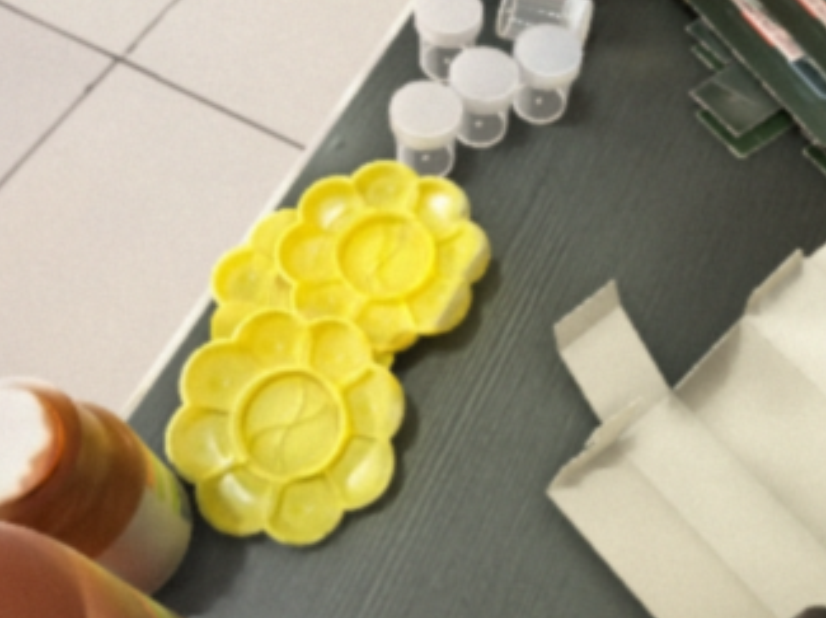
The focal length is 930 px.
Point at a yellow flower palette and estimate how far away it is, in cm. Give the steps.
Position in the image: (285, 420)
Edges: (266, 530), (303, 317)
Size in the image = √((303 − 266)² + (530 − 317)²) = 216 px
True size ≈ 7.6 cm
Depth = focal length × true size ÷ size in the image = 930 × 7.6 ÷ 216 = 32.7 cm
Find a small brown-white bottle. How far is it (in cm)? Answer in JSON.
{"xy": [141, 499], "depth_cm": 27.2}
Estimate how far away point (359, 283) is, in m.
0.368
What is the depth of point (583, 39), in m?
0.438
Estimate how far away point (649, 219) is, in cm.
40.1
